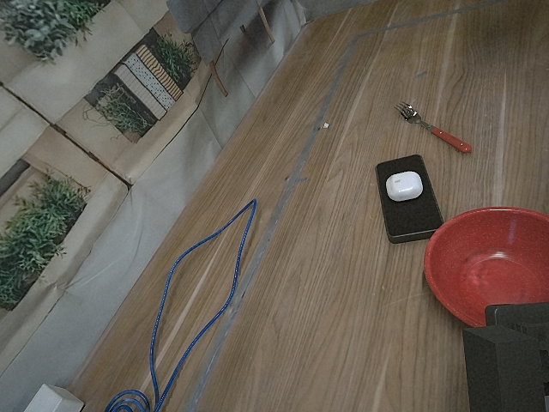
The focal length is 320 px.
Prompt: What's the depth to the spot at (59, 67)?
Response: 54.6 cm.

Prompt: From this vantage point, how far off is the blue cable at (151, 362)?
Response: 51.3 cm.

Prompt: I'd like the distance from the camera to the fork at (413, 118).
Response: 63.2 cm.

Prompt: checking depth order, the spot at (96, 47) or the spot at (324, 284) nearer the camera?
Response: The spot at (324, 284).

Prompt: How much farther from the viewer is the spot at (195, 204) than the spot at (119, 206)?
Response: 10.3 cm.

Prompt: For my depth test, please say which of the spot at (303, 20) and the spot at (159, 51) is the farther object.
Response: The spot at (303, 20).

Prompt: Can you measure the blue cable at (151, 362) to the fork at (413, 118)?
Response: 65.2 cm.

